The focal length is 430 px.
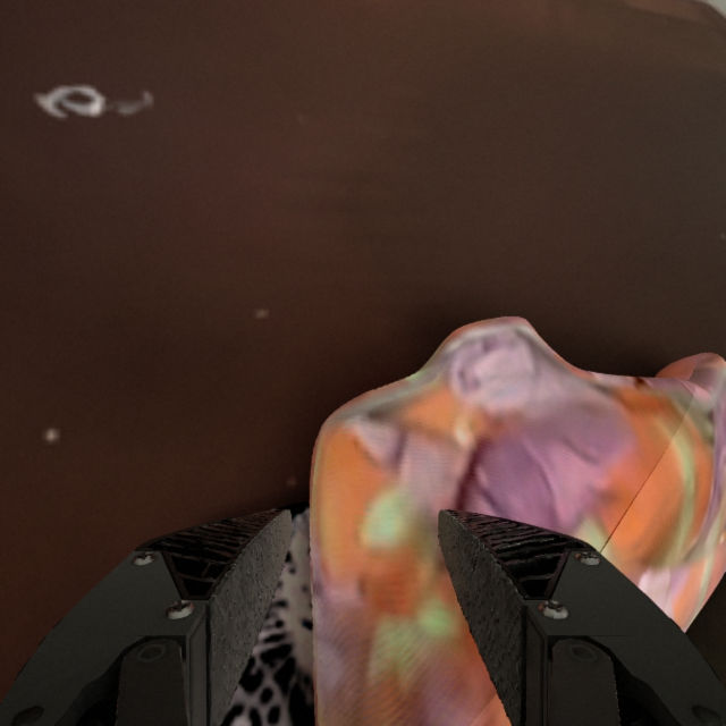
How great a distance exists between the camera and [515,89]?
306 mm

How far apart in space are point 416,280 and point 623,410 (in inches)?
5.04

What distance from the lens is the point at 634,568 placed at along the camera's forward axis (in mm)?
164

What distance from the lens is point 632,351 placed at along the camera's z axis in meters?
0.290

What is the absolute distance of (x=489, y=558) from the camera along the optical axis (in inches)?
3.75

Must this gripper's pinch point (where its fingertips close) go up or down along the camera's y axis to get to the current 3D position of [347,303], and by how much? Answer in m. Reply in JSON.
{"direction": "up", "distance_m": 0.089}

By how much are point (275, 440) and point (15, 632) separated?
12.9 centimetres

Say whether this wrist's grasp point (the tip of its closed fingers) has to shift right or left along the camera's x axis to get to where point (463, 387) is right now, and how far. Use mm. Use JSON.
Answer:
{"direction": "right", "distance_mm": 45}

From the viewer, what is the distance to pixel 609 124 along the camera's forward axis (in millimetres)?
325

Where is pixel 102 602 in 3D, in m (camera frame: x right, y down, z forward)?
(-0.048, 0.044, 0.078)

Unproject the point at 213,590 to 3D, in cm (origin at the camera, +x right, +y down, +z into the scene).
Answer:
(-2.9, 4.4, 8.3)

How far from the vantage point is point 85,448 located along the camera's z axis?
0.195 m

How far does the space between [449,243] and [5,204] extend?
0.772 feet

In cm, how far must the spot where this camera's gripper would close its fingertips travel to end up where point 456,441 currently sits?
4.9

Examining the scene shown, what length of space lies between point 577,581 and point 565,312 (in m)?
0.229

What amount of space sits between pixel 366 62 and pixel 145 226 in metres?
0.178

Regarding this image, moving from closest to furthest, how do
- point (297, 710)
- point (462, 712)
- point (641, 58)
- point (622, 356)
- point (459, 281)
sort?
point (462, 712), point (297, 710), point (459, 281), point (622, 356), point (641, 58)

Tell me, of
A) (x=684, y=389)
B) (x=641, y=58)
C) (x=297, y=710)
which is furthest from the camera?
(x=641, y=58)

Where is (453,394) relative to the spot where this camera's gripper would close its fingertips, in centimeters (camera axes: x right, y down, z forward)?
(3.9, -4.2, 3.8)

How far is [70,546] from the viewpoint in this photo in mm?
187

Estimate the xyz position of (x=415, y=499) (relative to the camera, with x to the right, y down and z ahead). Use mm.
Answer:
(20, 51, 158)

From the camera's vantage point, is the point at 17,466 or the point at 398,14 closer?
the point at 17,466

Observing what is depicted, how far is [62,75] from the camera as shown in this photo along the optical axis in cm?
22.4

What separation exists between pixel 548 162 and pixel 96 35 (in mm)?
288

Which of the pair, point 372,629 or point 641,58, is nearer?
point 372,629

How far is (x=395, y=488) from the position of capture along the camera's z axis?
0.160 meters

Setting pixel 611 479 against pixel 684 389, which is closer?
pixel 611 479
